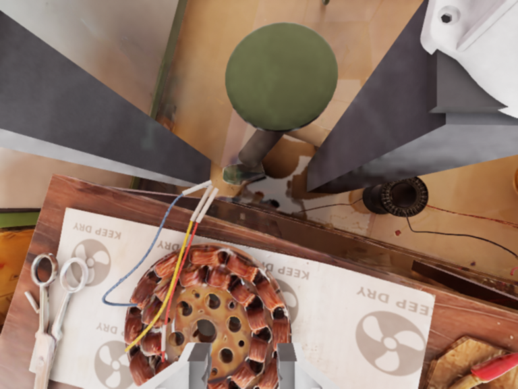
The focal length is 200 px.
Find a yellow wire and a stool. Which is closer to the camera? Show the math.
Yellow wire: at (201, 204), depth ≈ 15.7 cm
Stool: at (276, 78), depth ≈ 51.3 cm
Comparison: 15.7 < 51.3
Answer: yellow wire
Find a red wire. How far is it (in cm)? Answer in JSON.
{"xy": [204, 208], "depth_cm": 15.4}
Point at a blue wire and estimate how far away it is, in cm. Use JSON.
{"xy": [108, 292], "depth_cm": 13.0}
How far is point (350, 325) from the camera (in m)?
0.151
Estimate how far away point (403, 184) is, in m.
0.761
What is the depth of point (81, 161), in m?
0.436
